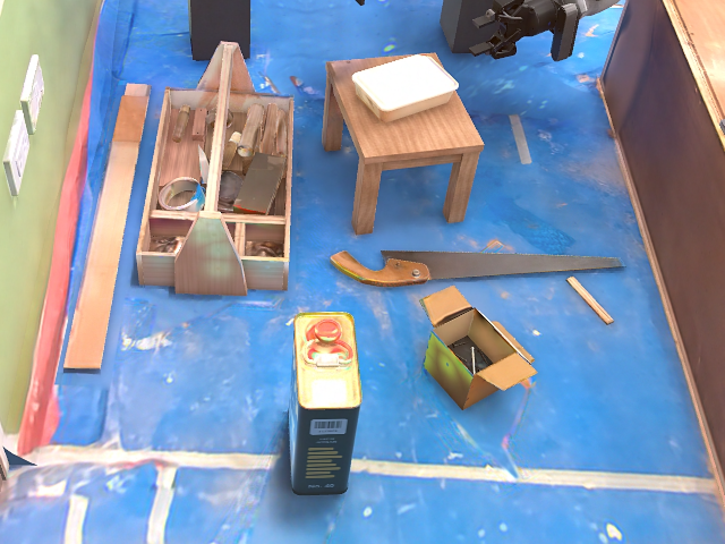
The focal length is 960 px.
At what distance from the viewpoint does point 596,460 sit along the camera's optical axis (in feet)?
5.141

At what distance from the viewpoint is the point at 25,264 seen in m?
1.561

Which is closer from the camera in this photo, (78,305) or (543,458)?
(543,458)

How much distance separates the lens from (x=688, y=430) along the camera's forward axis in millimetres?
1626

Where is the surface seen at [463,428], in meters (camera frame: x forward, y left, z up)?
(1.584, -0.167, -0.259)

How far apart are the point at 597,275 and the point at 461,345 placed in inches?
14.01

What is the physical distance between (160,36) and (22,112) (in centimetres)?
79.8

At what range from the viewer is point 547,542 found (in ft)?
4.790

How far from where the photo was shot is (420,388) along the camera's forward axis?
1.632 meters

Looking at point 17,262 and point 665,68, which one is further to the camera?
point 665,68

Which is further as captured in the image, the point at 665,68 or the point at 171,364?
the point at 665,68

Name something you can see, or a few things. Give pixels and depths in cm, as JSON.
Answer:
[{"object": "low wooden stool", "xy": [390, 150], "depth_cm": 173.1}, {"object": "hand saw", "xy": [441, 268], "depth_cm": 181.3}, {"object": "brown wooden slat", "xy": [129, 118], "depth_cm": 201.8}, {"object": "wooden toolbox", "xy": [189, 269], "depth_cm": 167.4}, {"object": "dark blue tin", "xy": [322, 376], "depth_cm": 134.2}]

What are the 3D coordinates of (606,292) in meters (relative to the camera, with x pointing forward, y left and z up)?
(1.823, -0.463, -0.040)

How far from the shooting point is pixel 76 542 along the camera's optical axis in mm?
1389

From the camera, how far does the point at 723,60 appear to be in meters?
1.790

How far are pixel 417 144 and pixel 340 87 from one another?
208mm

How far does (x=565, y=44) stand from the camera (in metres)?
1.845

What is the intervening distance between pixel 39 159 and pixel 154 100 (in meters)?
0.474
